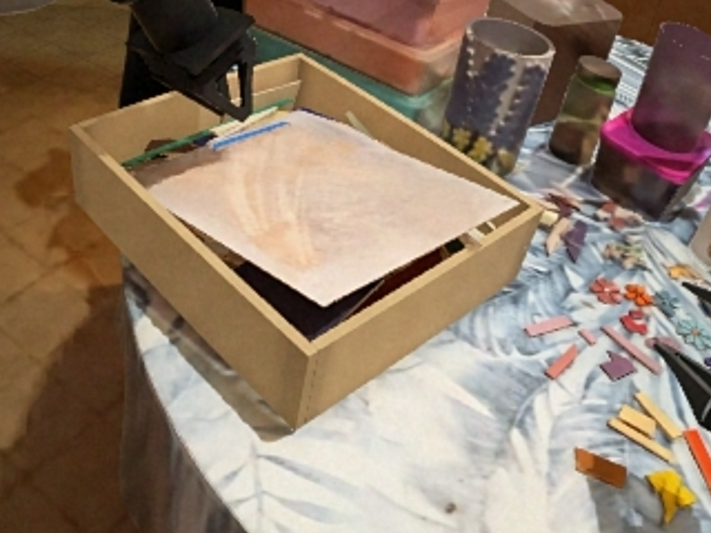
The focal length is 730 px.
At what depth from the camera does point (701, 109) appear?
744 millimetres

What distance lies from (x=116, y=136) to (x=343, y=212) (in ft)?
0.797

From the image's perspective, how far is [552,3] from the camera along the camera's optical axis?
0.883 m

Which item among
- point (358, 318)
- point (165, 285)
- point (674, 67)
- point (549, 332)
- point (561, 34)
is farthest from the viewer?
point (561, 34)

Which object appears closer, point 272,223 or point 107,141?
point 272,223

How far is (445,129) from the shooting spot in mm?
810

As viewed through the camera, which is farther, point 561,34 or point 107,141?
point 561,34

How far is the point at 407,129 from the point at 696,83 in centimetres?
32.7

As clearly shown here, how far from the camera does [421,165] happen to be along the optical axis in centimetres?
66.8

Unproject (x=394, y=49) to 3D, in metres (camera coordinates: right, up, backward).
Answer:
(0.043, 0.235, -0.770)

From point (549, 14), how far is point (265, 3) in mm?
349

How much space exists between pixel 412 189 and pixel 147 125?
266 mm

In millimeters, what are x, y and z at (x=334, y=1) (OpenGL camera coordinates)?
(-22, 302, -794)

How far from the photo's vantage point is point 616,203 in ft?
2.727

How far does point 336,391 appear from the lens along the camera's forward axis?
0.539 metres

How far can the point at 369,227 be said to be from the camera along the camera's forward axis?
564mm

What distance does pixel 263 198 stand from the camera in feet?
1.942
